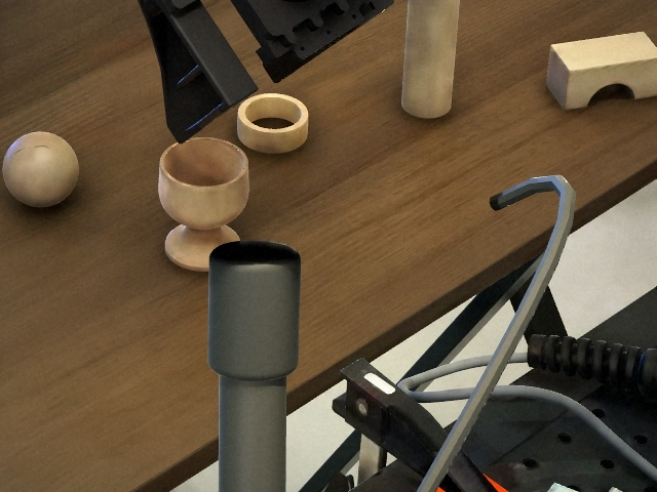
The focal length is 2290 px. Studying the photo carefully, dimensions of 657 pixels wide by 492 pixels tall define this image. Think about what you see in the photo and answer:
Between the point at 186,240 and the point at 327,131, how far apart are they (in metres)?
0.146

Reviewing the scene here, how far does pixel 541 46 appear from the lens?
1.411 m

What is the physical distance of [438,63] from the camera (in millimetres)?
1318

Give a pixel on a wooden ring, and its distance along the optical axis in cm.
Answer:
(291, 136), 130.2 cm

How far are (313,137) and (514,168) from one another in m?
0.118

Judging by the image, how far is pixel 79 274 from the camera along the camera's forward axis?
1211mm

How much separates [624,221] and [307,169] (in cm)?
121.8

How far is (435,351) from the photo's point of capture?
68.99 inches

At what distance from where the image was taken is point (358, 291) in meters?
1.209

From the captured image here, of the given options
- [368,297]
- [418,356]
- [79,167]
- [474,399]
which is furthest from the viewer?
[418,356]

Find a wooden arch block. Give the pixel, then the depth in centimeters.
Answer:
(604, 64), 134.4 centimeters

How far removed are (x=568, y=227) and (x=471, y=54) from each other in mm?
815

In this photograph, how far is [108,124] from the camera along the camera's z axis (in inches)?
52.10

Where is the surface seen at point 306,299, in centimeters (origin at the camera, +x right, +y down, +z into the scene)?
(-1.2, 2.8, 120.2)

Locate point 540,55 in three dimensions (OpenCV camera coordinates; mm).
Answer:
(130, -117, 1403)

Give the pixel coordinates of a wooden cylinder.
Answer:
(421, 67)

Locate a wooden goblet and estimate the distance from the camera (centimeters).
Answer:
(208,172), 122.1 centimeters

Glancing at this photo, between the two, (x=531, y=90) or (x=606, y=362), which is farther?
(x=531, y=90)

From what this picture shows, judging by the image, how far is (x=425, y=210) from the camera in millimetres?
1270

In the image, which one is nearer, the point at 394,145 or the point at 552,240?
the point at 552,240

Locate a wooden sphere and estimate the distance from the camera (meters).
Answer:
[48,175], 1.230 meters

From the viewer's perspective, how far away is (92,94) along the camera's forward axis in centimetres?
134.7
